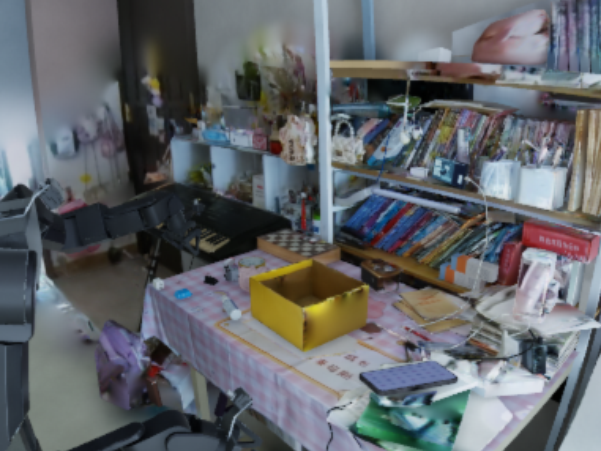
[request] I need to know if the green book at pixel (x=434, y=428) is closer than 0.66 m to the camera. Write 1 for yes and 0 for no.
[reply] 0
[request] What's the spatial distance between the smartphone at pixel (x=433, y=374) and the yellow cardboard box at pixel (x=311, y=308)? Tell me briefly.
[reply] Roughly 0.321 m in a straight line.
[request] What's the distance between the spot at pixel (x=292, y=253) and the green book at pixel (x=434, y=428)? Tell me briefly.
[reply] 0.907 m
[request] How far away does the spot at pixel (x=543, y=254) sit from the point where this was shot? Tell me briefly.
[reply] Roughly 1.068 m from the viewpoint.
